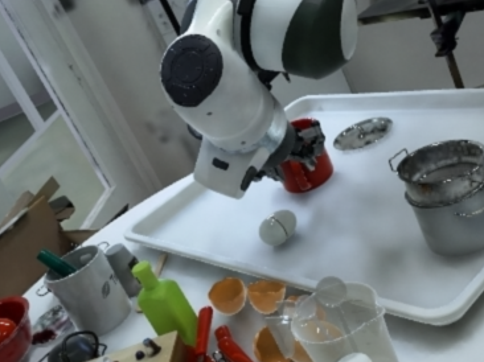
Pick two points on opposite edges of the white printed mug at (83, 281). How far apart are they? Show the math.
Real size ≈ 12.7 cm
Edge pixels: (66, 254), (115, 328)
Size in pixels = sqrt((115 - 66)^2 + (328 - 254)^2) = 89 px
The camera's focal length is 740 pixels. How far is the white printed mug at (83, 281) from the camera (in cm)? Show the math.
Distance from the camera = focal length * real size / size in pixels = 740 * 12.7 / 89 = 105.6 cm
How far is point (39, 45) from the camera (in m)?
2.628
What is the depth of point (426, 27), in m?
2.682
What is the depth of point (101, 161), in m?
2.784
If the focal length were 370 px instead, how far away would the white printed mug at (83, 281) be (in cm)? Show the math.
Distance from the camera = focal length * real size / size in pixels = 370 * 12.7 / 89 = 52.8 cm
